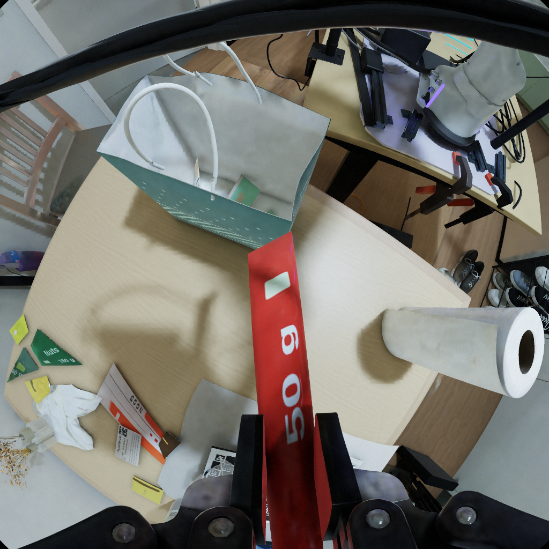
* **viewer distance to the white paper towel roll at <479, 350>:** 8.2 inches.
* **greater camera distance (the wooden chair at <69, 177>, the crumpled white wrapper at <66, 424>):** The wooden chair.
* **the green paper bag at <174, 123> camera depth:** 12.4 inches.
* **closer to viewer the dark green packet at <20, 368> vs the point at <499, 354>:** The point at <499, 354>.
